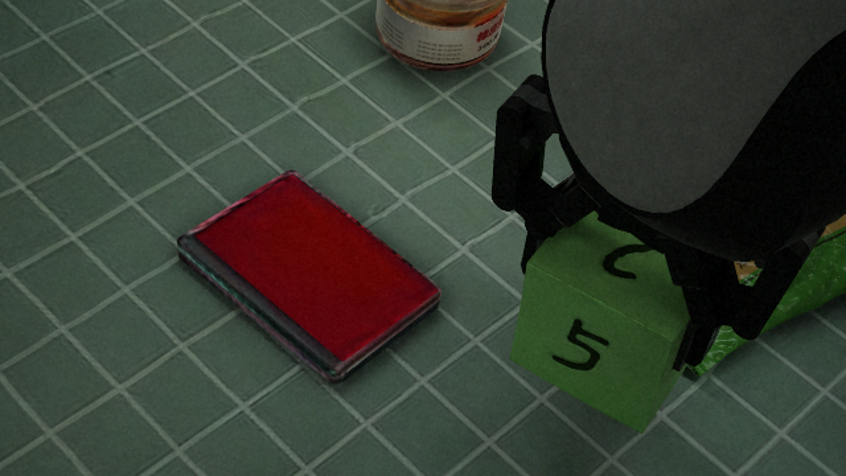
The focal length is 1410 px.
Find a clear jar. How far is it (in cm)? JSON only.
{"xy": [440, 41], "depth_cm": 83.4}
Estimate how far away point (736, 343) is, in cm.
73.4
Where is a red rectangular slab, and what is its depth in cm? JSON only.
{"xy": [340, 381], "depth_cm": 70.4}
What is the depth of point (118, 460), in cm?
66.8
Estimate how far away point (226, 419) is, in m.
0.688
